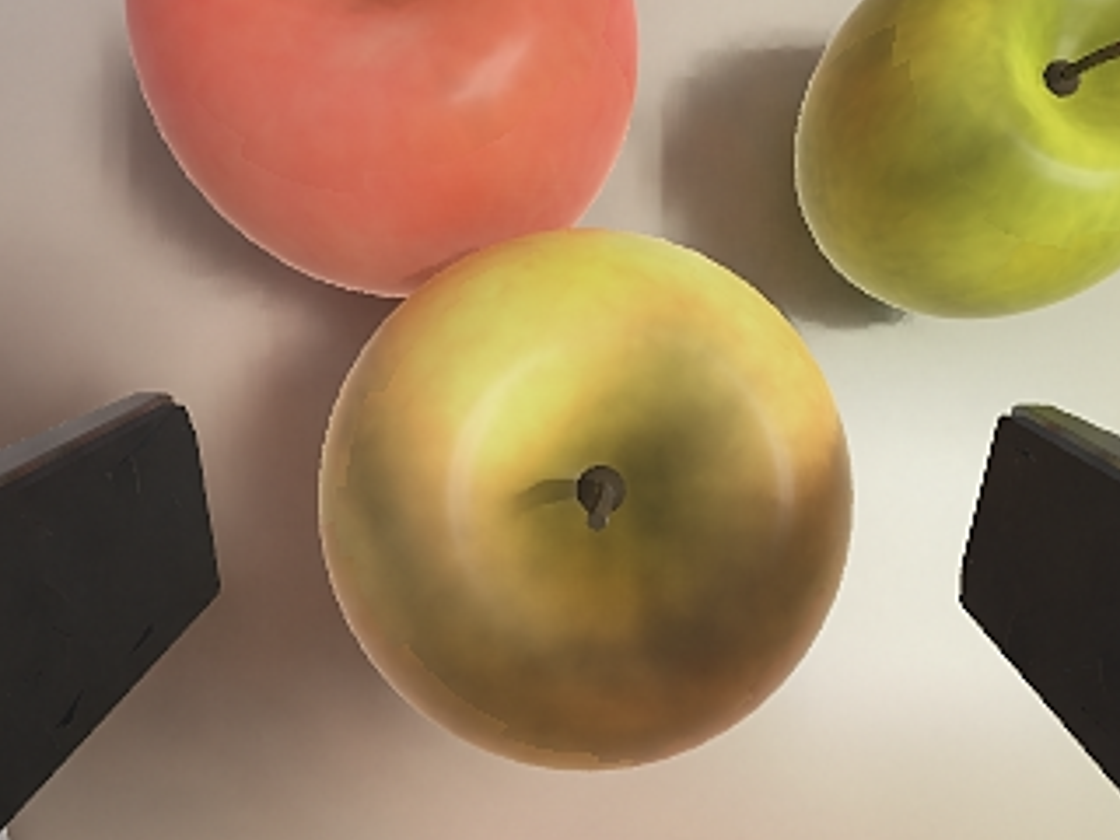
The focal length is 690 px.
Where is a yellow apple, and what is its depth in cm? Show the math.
Pixel: (537, 593)
Edges: (465, 259), (706, 741)
Size in pixels = √((706 − 465)² + (741 − 259)²) = 539 px
True size ≈ 6.2 cm
Distance from the camera = focal length × true size ÷ size in pixels = 690 × 6.2 ÷ 539 = 7.9 cm
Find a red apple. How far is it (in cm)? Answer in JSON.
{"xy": [397, 131], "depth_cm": 8.6}
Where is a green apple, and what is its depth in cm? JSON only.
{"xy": [1006, 36], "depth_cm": 10.0}
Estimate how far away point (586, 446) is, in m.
0.083
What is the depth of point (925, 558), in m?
0.149
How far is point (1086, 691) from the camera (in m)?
0.061
